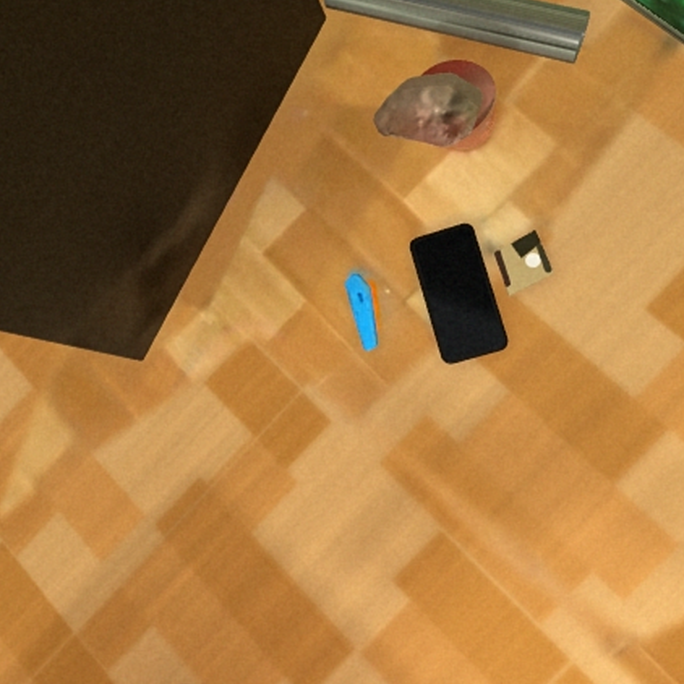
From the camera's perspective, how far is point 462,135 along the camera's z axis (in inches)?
32.38

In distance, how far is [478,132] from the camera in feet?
2.89

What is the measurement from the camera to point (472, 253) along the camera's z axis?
0.97 m

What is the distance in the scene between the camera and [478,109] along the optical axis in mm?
814

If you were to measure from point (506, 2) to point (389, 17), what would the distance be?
0.14 metres

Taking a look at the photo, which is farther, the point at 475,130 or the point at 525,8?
the point at 525,8

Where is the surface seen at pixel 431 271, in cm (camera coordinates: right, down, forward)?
(10.2, -8.1, 97.3)

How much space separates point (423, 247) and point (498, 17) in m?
0.27

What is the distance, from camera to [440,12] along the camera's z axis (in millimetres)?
961

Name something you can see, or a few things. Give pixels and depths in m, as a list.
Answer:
- red cylinder (427,99): 0.811 m
- grey pipe (451,7): 0.955 m
- blue utility knife (359,295): 0.987 m
- black flat rectangle (459,303): 0.962 m

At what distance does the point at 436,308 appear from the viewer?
38.06 inches

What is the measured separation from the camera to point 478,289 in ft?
3.15

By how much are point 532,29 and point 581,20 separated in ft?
0.17

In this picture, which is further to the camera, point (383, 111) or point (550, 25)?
point (550, 25)

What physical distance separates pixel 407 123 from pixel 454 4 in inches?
8.94

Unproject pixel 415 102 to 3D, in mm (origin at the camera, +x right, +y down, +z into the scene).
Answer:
(71, -231, 813)

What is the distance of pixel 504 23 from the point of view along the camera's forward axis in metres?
0.94
